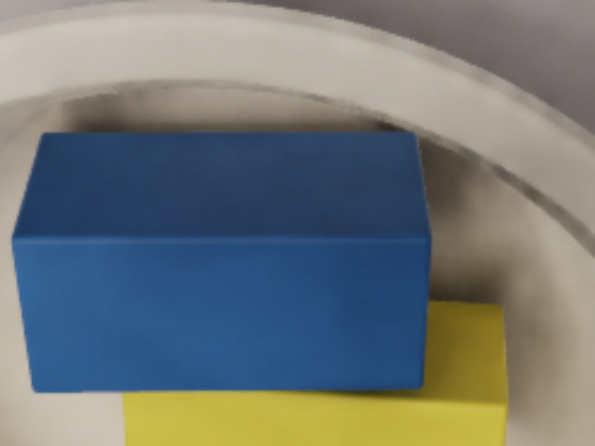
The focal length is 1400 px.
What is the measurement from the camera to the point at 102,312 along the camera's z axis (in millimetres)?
200

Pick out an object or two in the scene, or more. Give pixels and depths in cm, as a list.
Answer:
- long blue block [222,295]: 19.9 cm

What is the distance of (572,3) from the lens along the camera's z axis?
21.1 centimetres

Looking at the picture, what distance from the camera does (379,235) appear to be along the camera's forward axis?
19.3 centimetres

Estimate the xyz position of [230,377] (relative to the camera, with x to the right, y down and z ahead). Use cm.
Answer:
(-1.0, 2.3, 20.7)

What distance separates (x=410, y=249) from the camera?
0.637 ft

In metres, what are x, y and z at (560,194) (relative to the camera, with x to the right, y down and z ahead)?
(0.030, -0.003, 0.159)

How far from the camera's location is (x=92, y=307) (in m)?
0.200

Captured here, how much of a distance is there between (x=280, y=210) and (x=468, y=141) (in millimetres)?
47

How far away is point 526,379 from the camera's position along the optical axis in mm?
241

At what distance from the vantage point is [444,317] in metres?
0.228

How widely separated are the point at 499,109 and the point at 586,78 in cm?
6.6

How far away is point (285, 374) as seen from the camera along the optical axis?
207 mm
